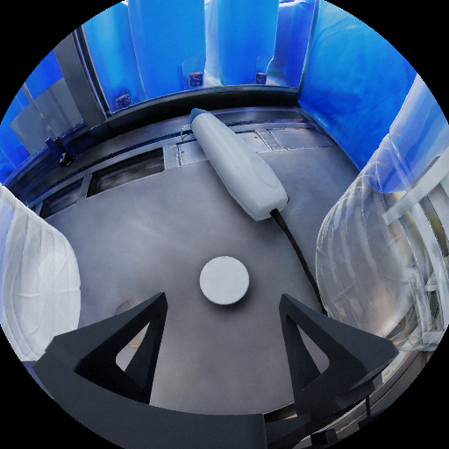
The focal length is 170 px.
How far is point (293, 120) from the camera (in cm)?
31.2
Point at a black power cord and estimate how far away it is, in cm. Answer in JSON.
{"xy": [289, 234], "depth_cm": 15.7}
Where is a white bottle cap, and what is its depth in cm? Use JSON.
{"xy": [217, 279], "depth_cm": 14.9}
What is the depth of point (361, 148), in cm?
19.5
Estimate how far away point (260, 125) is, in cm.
29.4
